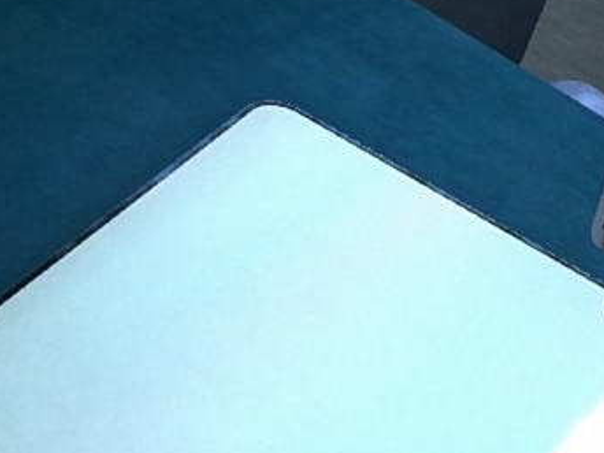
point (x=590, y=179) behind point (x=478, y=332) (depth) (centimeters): 9.8
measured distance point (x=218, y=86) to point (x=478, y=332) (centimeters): 14.9
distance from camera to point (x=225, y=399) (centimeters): 56.1
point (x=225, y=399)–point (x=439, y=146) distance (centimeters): 18.2
